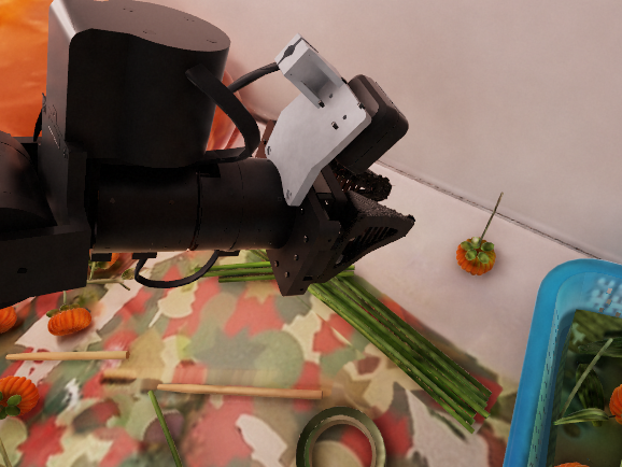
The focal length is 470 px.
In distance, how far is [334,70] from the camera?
250 mm

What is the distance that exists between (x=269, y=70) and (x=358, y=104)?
0.108m

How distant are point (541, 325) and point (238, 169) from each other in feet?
0.718

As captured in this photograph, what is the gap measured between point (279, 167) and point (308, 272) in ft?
0.212

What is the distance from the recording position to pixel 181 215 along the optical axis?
248mm

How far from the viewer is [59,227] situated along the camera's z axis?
8.06 inches

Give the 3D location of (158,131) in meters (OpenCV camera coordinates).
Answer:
(-0.067, -0.045, 0.209)

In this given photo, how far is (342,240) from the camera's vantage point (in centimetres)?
28.4

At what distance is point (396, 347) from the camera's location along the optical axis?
37.9 cm

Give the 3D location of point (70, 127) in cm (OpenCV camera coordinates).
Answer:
(-9.9, -4.4, 19.7)

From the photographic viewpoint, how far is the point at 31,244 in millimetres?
198

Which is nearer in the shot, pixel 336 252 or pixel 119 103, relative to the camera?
pixel 119 103

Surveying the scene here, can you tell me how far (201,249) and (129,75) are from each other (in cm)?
10.8

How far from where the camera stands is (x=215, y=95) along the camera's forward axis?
0.196 m

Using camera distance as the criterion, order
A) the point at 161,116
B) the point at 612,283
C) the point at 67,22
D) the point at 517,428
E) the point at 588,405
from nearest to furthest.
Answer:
the point at 67,22 < the point at 161,116 < the point at 517,428 < the point at 588,405 < the point at 612,283

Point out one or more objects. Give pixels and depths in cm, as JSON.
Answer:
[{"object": "blue plastic basket", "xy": [563, 282], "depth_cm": 32.6}]

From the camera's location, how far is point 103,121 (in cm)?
20.2

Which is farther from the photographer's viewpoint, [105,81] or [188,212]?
[188,212]
